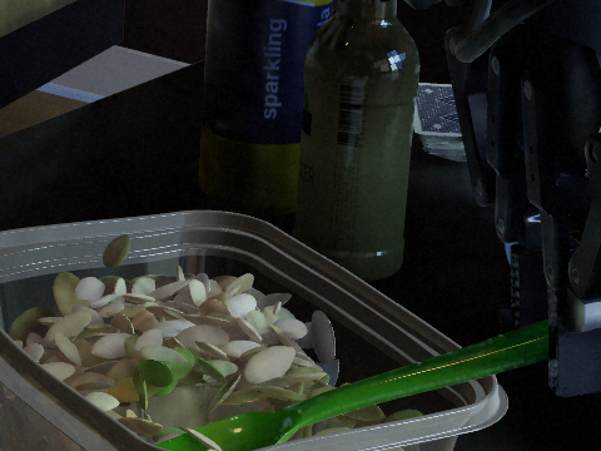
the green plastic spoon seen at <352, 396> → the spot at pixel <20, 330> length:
6 in
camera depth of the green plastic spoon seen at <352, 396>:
27 in
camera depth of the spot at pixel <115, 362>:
29 in
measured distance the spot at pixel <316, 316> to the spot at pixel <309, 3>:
10 in
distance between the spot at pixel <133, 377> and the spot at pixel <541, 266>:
5 in
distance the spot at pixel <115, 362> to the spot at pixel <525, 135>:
7 in
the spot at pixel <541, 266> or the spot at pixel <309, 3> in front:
the spot at pixel <541, 266>
